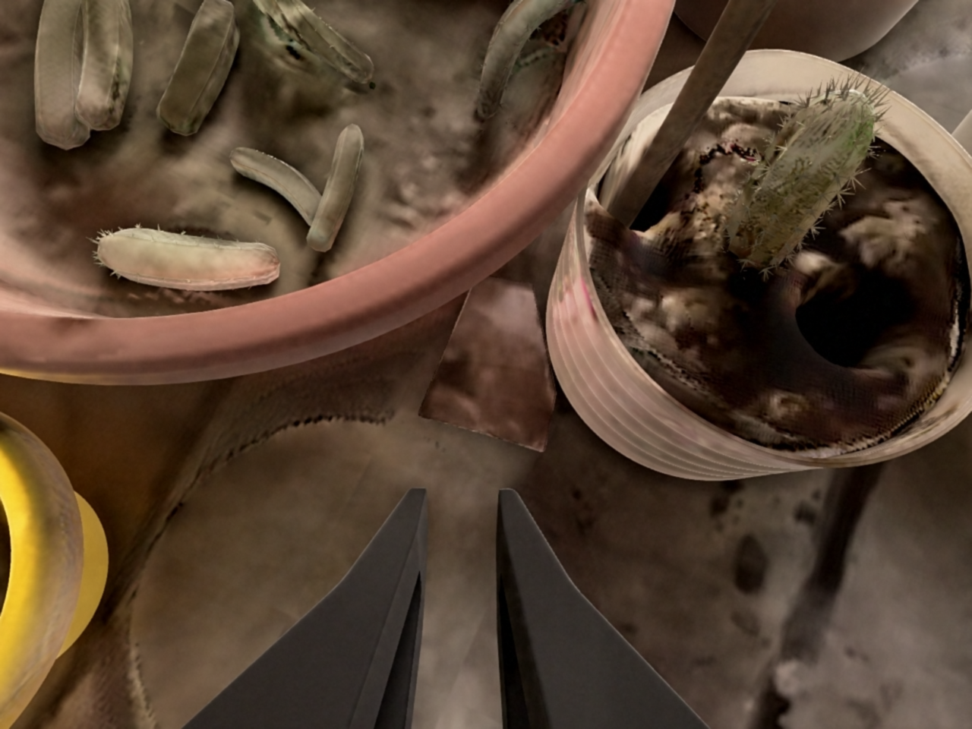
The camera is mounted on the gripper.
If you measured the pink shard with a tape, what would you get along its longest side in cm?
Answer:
4.6 centimetres
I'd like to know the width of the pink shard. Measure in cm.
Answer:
3.1 centimetres
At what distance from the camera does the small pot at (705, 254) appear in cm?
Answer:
12.1 centimetres
